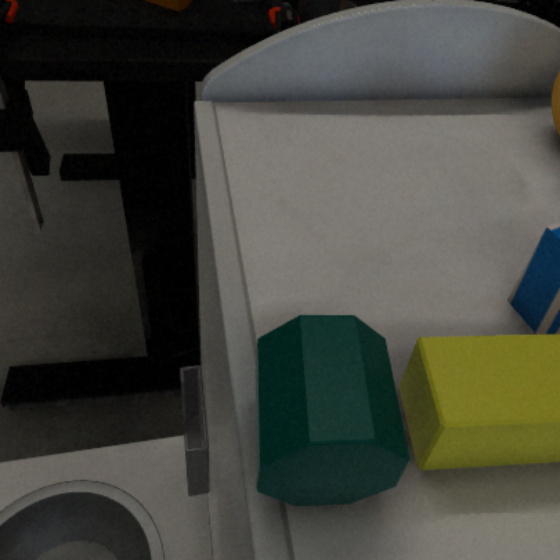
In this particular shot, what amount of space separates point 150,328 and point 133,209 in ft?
0.861

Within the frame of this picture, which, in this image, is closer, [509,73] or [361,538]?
[361,538]

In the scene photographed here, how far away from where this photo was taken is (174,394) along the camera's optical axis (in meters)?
1.109

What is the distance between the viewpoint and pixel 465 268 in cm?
23.5

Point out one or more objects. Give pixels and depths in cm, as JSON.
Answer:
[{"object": "green octagonal block", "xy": [329, 369], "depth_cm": 15.4}, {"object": "toy kitchen panel", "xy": [357, 42], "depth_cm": 28.8}, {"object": "black orange clamp", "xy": [21, 140], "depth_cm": 56.0}, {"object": "yellow block", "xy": [499, 407], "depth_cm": 16.2}]

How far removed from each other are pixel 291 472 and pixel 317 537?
26 mm

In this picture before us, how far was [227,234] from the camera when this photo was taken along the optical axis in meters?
0.236

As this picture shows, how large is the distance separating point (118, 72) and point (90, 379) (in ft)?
2.237

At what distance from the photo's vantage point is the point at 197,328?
997 millimetres

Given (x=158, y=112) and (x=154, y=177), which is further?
(x=154, y=177)

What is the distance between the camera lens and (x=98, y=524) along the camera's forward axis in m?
0.567

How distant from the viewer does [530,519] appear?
0.563ft

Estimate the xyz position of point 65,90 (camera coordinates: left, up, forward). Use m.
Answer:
(0.632, 0.566, 1.734)

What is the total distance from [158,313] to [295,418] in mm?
831

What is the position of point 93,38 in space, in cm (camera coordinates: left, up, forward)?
(18.1, 23.6, 56.2)

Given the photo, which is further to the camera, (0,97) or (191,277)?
(191,277)

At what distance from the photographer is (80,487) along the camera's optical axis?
1.809 ft

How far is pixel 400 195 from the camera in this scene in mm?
262
